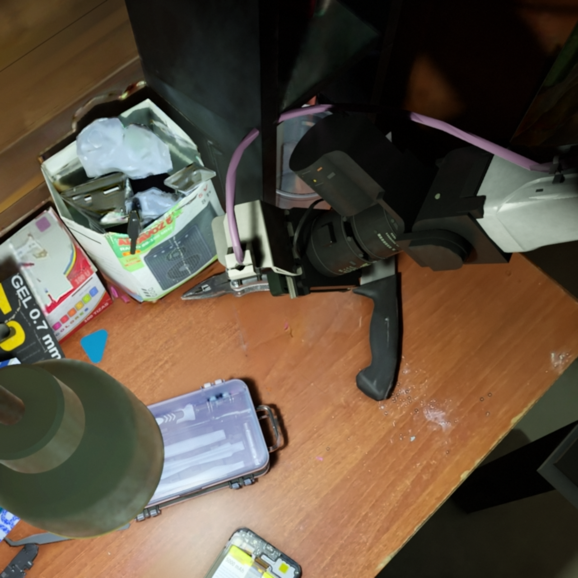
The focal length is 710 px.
closer to camera (the knife at 386,300 vs the spot at 484,470) ... knife at 386,300
the tool box at 226,438 distance from viewpoint (centimetres) ... 66.1
the spot at 88,251 depth (centimetres) ... 68.3
the spot at 86,149 depth from viewpoint (centimetres) ... 64.6
the spot at 60,281 to the spot at 345,105 depth separation (centimetres) ... 9.8
the spot at 469,119 depth (from camera) (centimetres) ... 85.8
range to the spot at 162,0 (centimetres) ... 53.6
